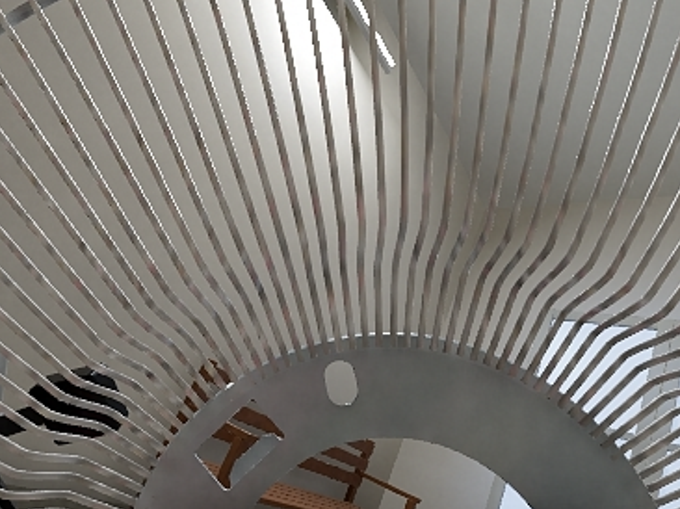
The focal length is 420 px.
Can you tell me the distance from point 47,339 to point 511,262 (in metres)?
1.88

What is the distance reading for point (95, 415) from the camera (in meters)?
0.23

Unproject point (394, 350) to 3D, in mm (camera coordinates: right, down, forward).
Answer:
(9, 17, 71)

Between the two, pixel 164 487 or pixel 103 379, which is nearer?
pixel 164 487

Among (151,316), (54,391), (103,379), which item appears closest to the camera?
(54,391)

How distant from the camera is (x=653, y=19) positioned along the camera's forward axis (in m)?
0.09

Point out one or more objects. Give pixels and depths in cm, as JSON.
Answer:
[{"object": "white wire fan guard", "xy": [402, 368], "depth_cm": 7.0}]

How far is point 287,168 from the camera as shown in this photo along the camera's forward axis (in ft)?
0.23

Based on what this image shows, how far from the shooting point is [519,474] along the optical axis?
6.5cm

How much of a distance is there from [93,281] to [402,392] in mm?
1884

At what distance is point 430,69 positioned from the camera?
0.08 meters

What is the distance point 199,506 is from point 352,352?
3.6 centimetres

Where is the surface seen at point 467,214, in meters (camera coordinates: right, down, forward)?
(0.019, -0.005, 0.068)

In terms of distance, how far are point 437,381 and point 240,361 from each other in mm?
34

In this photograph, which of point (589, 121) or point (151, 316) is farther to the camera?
point (151, 316)

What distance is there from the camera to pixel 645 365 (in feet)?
0.23

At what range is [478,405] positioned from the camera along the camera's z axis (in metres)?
0.07

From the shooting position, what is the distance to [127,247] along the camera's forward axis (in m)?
1.76
